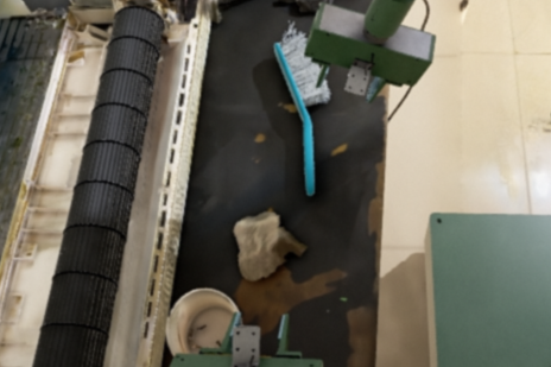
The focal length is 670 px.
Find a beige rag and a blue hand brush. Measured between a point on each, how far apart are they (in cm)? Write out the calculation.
Beige rag: pixel (254, 247), depth ~ 104.4 cm
Blue hand brush: pixel (303, 71), depth ~ 117.8 cm
Gap in the image plane ~ 28.9 cm
Depth gap = 117.8 - 104.4 = 13.4 cm
Straight-line distance = sqrt(gap in the image plane**2 + depth gap**2) = sqrt(28.9**2 + 13.4**2) = 31.9 cm
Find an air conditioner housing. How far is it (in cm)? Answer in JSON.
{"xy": [39, 267], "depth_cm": 108.5}
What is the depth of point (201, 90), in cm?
123.0
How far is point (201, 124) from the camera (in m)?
1.195
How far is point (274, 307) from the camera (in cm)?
102.1
